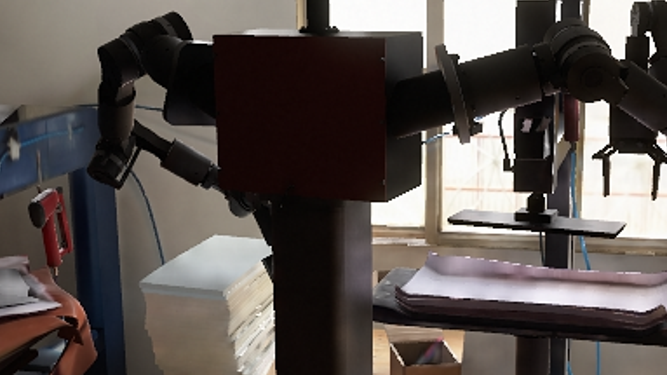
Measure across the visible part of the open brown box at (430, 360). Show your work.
Actual size ≈ 16.5 cm
Opposite edges: (390, 363), (457, 358)
Size in the image = sqrt((457 - 390)^2 + (363 - 358)^2) = 67 px
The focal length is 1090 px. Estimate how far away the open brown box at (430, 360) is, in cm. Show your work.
Depth = focal length * actual size / size in the image = 1090 * 16.5 / 67 = 268.4 cm
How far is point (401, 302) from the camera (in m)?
2.249
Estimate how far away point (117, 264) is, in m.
3.221
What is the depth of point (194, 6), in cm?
304.7
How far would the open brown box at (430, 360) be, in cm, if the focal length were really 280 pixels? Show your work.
Depth = focal length * actual size / size in the image = 280 * 16.5 / 67 = 69.0 cm
